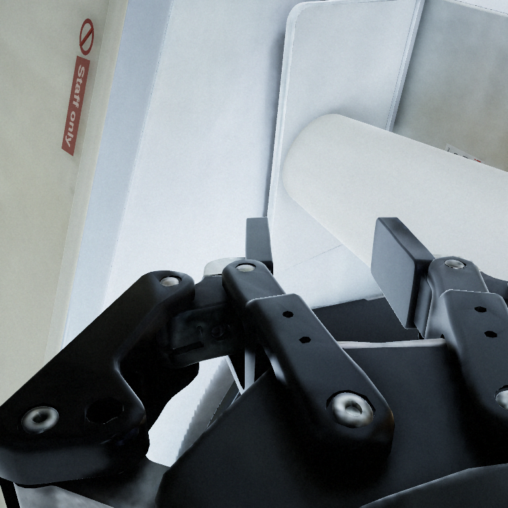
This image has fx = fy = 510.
fingertip offset to the spot at pixel 501,30: Right by 11.7 centimetres, up by 6.4 centimetres, forward by 13.3 centimetres.
forward distance from the gripper tips along the gripper's pointing direction to the spot at pixel 293,16: 12.1 centimetres.
forward distance from the gripper tips along the gripper's pointing direction to the spot at pixel 343,217: 9.0 centimetres.
